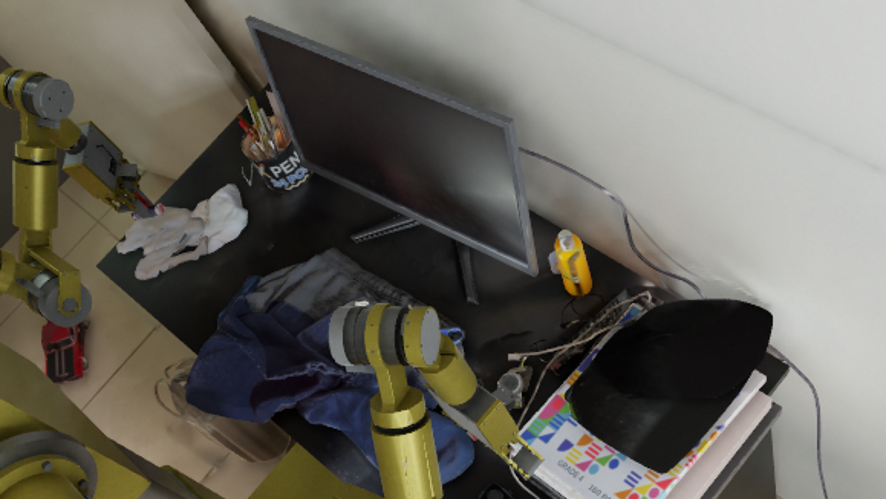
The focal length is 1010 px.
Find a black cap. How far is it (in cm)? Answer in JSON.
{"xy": [738, 335], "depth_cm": 135.5}
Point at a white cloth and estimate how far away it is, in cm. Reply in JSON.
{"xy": [227, 213], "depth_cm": 186.5}
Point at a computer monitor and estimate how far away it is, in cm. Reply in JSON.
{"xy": [455, 175], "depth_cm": 148.6}
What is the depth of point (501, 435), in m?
1.209
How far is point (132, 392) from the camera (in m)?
2.744
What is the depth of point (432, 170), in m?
1.517
